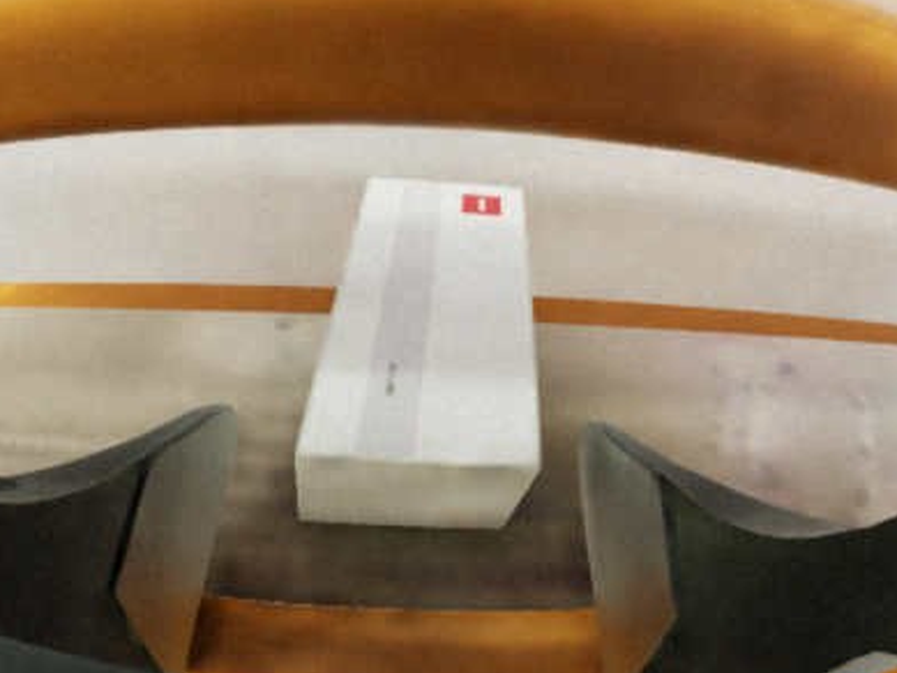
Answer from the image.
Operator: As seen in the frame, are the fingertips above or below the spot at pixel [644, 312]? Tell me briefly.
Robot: In the frame, the fingertips are below the spot at pixel [644, 312].
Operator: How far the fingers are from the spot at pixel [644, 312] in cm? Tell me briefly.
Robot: Approximately 11.6 cm.
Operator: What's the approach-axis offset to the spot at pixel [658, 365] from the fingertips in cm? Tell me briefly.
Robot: Close to 4.6 cm.
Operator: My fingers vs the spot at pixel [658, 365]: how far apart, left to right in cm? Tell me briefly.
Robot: Close to 8.0 cm to the right.
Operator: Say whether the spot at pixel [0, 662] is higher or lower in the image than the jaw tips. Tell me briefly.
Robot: The spot at pixel [0, 662] is lower in the image.
